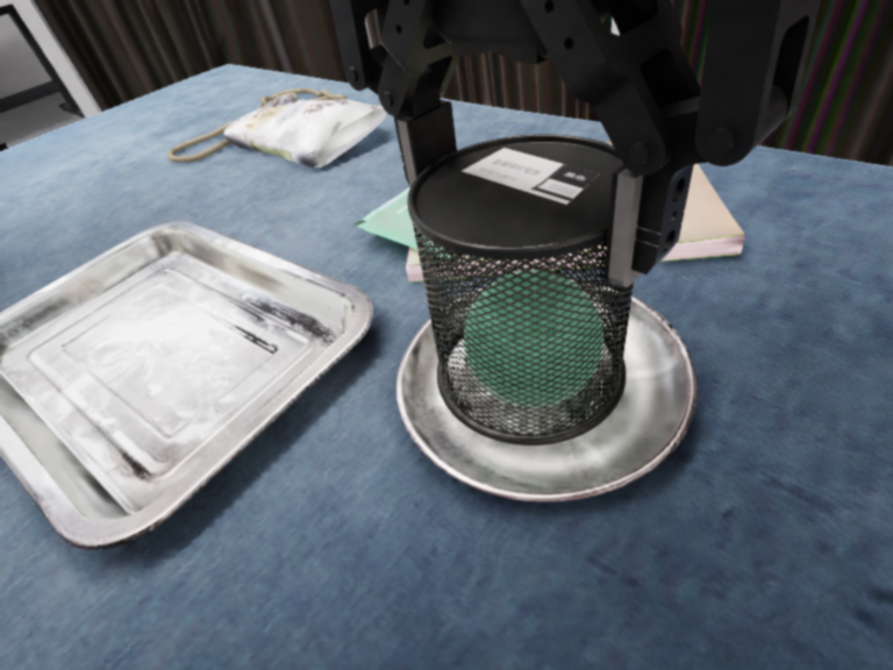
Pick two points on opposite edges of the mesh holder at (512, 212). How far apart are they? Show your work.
Physical span ≈ 12.6 cm
Edges: (510, 136), (537, 445)
Span in the image = √((537 − 510)² + (445 − 136)²) = 310 px
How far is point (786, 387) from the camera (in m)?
0.227
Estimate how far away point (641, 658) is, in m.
0.163
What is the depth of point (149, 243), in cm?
39.8
